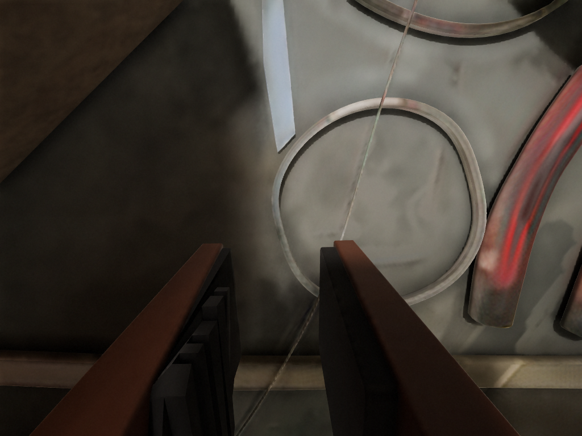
**Question:** Which one is closer up, point 47,25 or point 562,53?
A: point 47,25
B: point 562,53
**Answer:** A

**Question:** Is point 228,415 farther from the camera than point 508,164?
A: Yes
B: No
**Answer:** B

**Question:** At what distance from the camera does point 238,297 appear?
A: 13 cm
B: 7 cm
**Answer:** A

**Question:** what depth is the red handled pliers at 539,178 at
A: 11 cm
B: 24 cm
C: 52 cm
**Answer:** A

